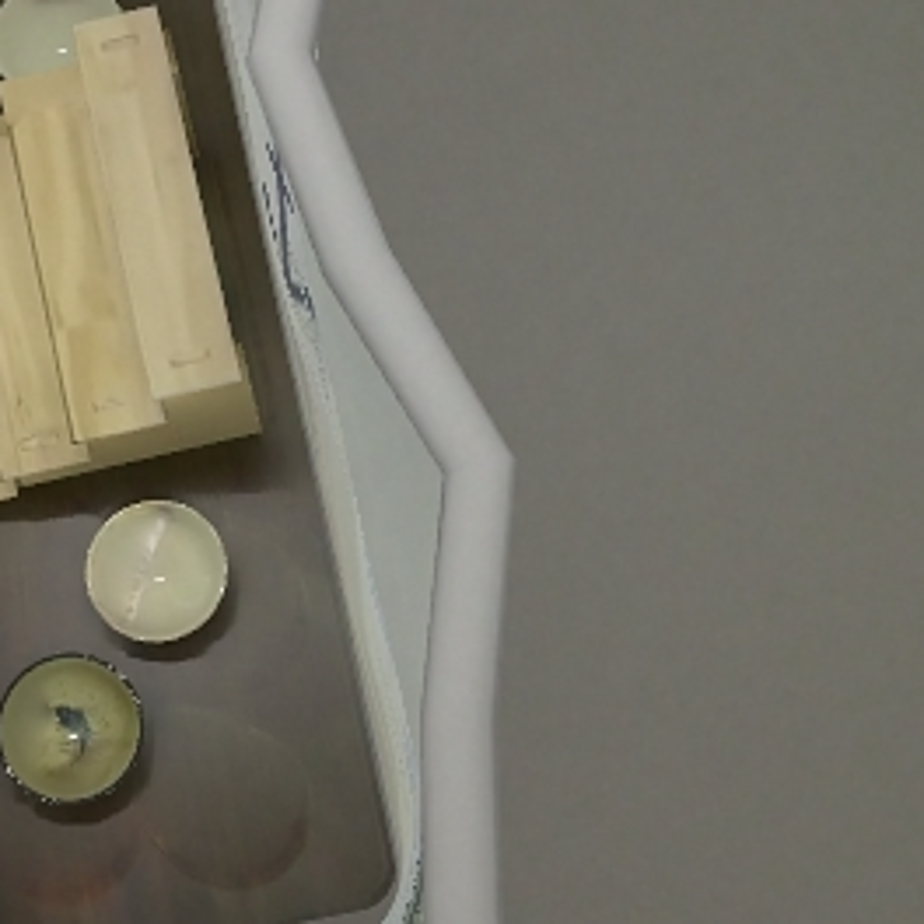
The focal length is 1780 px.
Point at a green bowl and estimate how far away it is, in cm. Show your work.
Pixel: (85, 701)
Edge pixels: (70, 651), (70, 804)
Apparent size = 804 - 651 = 153 px
Physical size ~ 11.6 cm
Distance from the camera = focal length * physical size / apparent size = 1780 * 11.6 / 153 = 135.0 cm
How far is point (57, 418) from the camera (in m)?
1.36
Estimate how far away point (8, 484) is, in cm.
140.8
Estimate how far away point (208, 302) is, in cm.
124.4
